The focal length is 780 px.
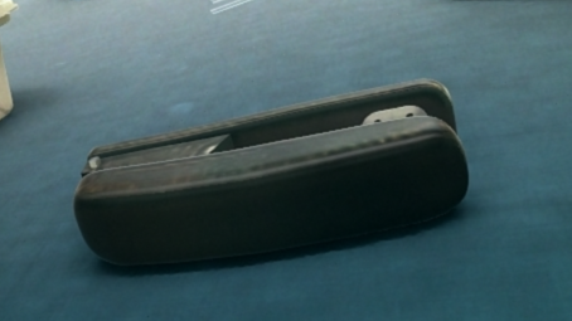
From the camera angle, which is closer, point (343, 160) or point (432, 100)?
point (343, 160)

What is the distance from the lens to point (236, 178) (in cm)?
21.7

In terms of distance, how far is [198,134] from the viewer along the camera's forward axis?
0.826ft

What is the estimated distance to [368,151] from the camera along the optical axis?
0.699 feet

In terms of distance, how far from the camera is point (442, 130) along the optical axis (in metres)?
0.216

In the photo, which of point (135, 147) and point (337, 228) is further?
point (135, 147)

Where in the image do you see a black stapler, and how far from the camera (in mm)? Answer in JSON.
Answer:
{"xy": [391, 136], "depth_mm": 215}

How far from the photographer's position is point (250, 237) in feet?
0.728

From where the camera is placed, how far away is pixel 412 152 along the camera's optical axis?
0.212 metres

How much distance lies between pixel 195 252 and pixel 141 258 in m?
0.018

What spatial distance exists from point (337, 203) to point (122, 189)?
0.063 m

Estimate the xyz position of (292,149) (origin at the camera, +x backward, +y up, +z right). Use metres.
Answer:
(-0.222, 0.003, 0.002)

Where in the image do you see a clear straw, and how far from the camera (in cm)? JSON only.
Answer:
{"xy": [226, 4], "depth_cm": 52.4}

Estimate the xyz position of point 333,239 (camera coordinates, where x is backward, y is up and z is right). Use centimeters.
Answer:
(-22.3, -2.3, 1.3)

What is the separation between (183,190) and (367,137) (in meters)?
0.054

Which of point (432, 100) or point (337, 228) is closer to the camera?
point (337, 228)

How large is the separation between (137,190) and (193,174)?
0.017 metres

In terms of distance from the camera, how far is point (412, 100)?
245 millimetres

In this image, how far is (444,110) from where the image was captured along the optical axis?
247 millimetres
